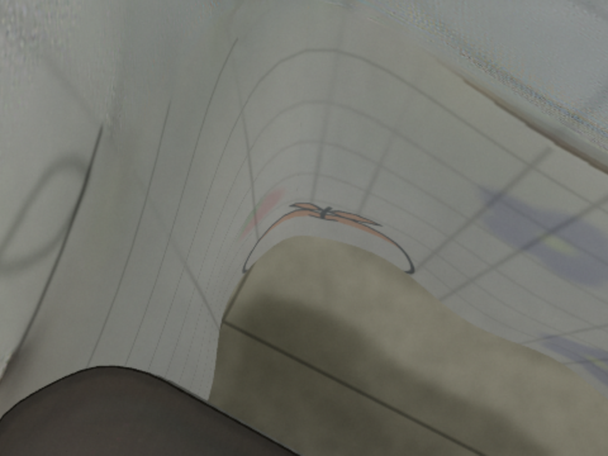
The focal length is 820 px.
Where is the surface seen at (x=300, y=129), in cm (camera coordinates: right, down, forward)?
(-0.2, -6.5, 54.3)

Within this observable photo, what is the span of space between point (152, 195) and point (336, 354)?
66.6 centimetres

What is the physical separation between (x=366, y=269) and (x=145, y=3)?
2.425ft

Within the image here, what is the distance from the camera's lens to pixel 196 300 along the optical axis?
19.82 inches

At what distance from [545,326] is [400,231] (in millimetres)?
146

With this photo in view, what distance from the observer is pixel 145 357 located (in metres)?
0.371

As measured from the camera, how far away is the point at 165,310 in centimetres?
38.7

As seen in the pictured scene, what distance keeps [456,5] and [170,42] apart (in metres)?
0.137

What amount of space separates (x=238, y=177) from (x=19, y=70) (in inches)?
13.87

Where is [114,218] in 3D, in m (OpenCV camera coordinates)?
(-0.054, -0.003, 0.231)

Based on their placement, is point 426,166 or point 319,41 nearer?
point 319,41

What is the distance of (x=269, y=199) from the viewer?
65.3 centimetres

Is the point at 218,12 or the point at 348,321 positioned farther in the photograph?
the point at 348,321

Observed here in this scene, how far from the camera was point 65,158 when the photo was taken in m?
0.178

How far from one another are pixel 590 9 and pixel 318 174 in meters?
0.359

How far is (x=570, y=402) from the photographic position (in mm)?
918

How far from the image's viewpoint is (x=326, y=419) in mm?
904

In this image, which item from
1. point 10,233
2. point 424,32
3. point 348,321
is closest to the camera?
point 10,233

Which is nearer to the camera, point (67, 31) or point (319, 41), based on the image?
point (67, 31)

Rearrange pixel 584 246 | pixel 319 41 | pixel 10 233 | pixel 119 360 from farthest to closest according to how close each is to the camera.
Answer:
pixel 584 246 → pixel 319 41 → pixel 119 360 → pixel 10 233

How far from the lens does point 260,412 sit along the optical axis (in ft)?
2.964

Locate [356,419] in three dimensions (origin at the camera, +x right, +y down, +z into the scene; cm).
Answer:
(5.8, 21.3, 90.5)

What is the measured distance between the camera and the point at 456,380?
91.9 cm
